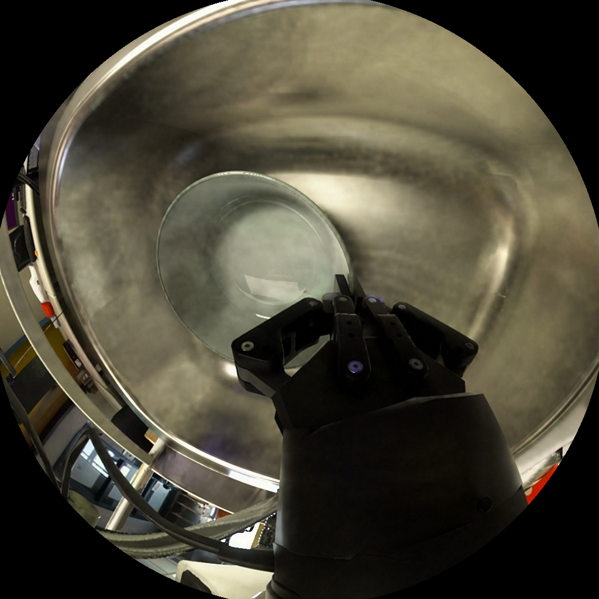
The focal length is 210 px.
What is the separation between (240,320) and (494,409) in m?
0.303

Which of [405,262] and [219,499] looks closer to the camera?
[405,262]

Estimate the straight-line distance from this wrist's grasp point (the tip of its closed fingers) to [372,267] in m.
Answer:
0.049

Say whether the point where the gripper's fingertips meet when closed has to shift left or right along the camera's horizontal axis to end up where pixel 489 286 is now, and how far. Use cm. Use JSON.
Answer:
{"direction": "right", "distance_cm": 16.4}

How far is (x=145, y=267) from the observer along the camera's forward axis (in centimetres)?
19.1

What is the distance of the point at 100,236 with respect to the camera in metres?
0.127

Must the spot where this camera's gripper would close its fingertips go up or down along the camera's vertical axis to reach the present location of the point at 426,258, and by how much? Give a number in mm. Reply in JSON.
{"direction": "up", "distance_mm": 30}

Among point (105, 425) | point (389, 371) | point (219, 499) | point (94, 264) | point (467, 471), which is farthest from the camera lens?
point (219, 499)

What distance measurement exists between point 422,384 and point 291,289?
0.547ft

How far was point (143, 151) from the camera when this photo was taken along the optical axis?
0.367ft

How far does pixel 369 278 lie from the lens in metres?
0.203

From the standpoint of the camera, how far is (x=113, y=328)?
0.157m

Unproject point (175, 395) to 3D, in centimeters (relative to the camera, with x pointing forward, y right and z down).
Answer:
(24.0, -17.2, 13.3)

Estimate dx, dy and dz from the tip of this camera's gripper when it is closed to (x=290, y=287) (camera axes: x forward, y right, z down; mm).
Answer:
(50, -46, -2)

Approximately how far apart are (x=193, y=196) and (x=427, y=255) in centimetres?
21.2

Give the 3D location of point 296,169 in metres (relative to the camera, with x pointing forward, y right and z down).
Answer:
(0.166, -0.003, -0.117)

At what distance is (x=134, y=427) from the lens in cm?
80.8

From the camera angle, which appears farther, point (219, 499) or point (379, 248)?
point (219, 499)

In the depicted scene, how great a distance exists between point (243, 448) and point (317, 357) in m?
0.227

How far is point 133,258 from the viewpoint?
17.3 centimetres

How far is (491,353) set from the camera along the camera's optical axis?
0.158m

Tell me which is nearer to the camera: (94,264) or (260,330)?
(260,330)

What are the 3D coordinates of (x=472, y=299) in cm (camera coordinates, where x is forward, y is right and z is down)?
(17.7, 18.9, 0.0)

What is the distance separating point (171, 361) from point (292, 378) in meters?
0.253

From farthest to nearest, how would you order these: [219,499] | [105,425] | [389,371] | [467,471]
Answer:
[219,499], [105,425], [389,371], [467,471]

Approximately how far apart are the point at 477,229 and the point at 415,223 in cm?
6.9

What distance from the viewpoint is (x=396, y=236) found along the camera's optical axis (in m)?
0.175
